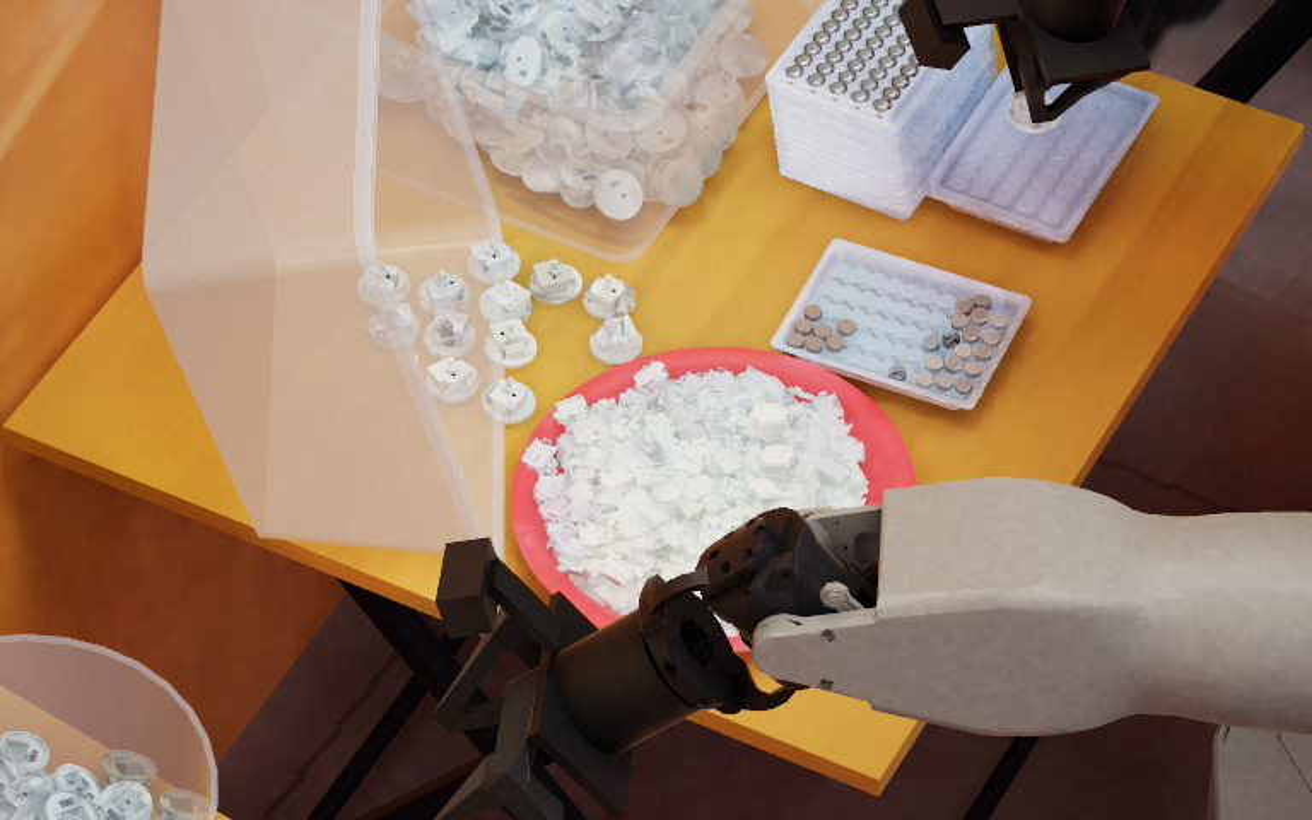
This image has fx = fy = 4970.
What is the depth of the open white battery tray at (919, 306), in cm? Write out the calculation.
True size ≈ 13.2 cm
Edge pixels: (799, 293), (1001, 357)
Size in the image = √((1001 − 799)² + (357 − 293)²) = 212 px
Depth = focal length × true size / size in the image = 4970 × 13.2 / 212 = 309.5 cm
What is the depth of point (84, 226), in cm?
303.5
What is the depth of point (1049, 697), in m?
2.312
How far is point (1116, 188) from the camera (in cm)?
311.6
